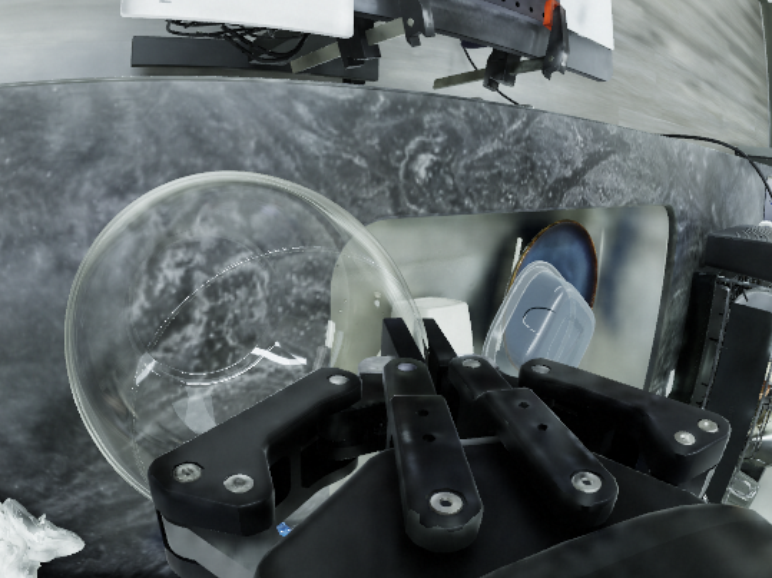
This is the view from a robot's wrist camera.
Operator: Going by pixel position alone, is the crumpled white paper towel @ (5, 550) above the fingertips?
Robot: No.
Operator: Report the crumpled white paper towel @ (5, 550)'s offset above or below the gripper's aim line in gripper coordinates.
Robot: Move the gripper 14.6 cm down.
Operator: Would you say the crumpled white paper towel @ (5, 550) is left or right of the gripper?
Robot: The answer is left.
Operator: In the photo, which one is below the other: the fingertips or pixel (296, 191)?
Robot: In the photo, the fingertips are below pixel (296, 191).
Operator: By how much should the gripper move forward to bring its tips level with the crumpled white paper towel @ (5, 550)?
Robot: 0.7 cm ahead.
